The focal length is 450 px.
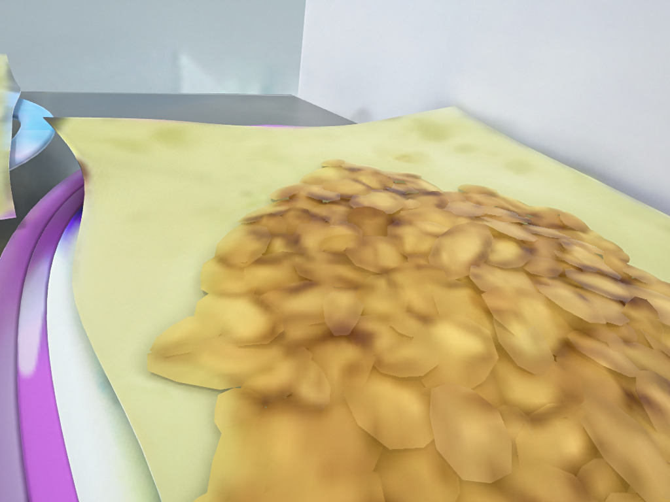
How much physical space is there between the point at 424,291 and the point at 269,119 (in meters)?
0.347

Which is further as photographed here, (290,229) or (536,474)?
(290,229)

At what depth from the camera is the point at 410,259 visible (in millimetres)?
184

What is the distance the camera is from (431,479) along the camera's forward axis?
97 millimetres

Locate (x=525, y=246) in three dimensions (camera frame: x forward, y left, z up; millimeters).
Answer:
(214, -91, 2)

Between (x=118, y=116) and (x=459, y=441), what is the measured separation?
40.4 cm

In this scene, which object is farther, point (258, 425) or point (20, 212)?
point (20, 212)

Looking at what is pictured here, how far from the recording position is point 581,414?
11.6 cm

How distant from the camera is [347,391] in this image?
0.119 m

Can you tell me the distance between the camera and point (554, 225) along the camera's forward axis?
0.258 m

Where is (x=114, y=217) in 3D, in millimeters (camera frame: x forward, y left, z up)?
(188, 93, 14)

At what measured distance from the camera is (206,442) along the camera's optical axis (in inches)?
4.14

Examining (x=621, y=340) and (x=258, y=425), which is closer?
(x=258, y=425)

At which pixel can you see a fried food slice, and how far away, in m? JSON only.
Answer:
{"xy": [470, 242], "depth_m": 0.200}

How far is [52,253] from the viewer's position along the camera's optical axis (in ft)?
0.525

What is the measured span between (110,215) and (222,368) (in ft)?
0.336

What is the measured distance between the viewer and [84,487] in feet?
0.298

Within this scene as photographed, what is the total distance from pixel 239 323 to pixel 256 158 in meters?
0.172
